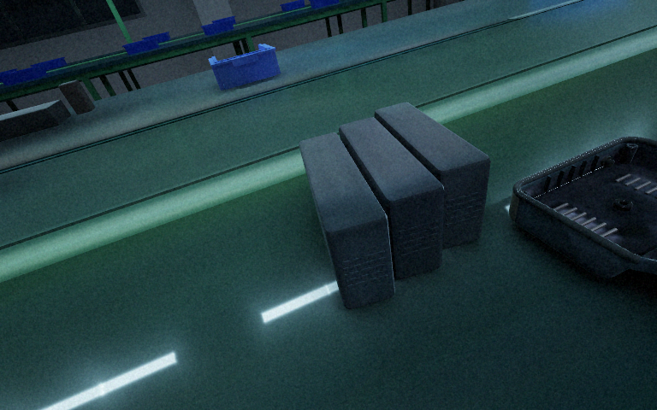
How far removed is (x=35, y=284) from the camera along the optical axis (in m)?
0.23

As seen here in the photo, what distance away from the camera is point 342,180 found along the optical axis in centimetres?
15.7

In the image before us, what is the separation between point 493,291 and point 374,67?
1.690 ft

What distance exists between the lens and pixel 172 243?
0.781ft

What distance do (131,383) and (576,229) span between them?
0.739ft

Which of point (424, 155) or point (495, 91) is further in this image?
point (495, 91)

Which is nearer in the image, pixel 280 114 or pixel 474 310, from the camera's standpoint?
pixel 474 310

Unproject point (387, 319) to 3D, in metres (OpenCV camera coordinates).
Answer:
(0.029, 0.057, 0.151)

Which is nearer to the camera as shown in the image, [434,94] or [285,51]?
[434,94]

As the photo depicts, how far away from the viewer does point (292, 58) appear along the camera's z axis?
81.8 cm

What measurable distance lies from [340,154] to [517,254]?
0.370 feet

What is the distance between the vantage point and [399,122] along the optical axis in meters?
0.20

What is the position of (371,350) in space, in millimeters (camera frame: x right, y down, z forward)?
(20, 67, 140)

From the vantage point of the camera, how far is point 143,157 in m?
0.41

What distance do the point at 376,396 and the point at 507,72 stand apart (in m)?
0.44

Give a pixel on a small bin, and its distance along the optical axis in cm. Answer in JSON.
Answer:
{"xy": [235, 70], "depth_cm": 64.2}

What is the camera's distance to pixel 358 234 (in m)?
0.13

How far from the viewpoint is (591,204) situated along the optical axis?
174 millimetres
